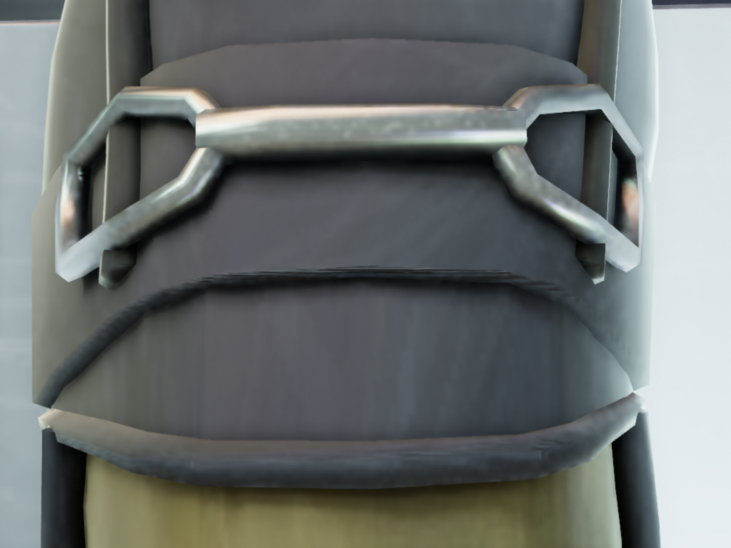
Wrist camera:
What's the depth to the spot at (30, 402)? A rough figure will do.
From the lens, the spot at (30, 402) is about 6 in away.
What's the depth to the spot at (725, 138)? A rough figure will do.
From the lens, the spot at (725, 138) is about 6 in away.
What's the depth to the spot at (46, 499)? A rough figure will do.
From the lens, the spot at (46, 499) is about 3 in away.
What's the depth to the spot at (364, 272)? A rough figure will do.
From the lens, the spot at (364, 272) is about 2 in away.
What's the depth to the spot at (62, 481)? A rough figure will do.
From the lens, the spot at (62, 481) is about 3 in away.
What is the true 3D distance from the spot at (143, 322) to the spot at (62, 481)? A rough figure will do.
As the crow flies, the spot at (143, 322) to the spot at (62, 481) is 1 in.
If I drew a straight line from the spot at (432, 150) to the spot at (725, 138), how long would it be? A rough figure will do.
The spot at (725, 138) lies at a distance from the spot at (432, 150) of about 4 in.
